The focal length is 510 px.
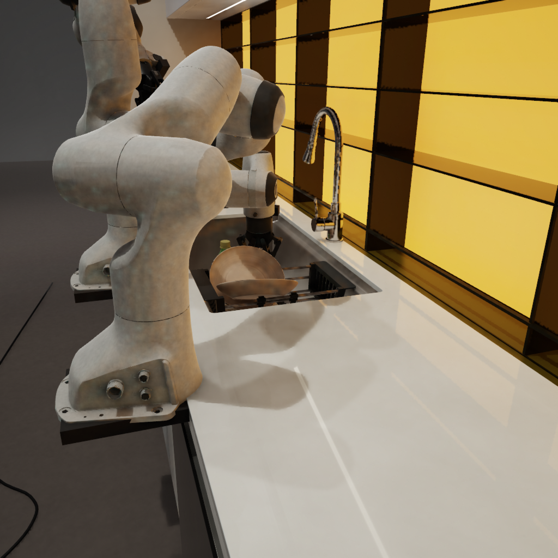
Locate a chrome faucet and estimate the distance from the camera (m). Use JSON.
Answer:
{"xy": [336, 223], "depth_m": 1.489}

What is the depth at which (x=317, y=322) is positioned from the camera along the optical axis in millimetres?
1019

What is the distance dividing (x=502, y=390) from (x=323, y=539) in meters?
0.41

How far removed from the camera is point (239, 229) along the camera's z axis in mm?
1834

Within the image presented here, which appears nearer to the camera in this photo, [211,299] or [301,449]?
[301,449]

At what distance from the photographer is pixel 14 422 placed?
204.8cm

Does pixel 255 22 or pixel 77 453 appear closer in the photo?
pixel 77 453

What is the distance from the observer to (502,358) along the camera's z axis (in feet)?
2.94

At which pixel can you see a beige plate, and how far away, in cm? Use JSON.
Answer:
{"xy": [260, 287], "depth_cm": 116.9}

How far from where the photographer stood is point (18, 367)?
95.69 inches

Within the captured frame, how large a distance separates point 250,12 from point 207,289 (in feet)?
5.13

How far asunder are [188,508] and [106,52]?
0.88m

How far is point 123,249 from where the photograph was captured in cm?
71.5

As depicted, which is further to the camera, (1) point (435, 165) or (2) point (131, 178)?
(1) point (435, 165)

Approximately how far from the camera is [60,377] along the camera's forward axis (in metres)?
2.35

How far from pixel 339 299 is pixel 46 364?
185.6 cm

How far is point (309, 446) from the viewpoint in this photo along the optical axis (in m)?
0.68

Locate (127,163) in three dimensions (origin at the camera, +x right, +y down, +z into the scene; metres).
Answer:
(-0.190, -0.145, 0.646)

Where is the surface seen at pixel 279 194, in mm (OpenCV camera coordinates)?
(1, -344, 2104)
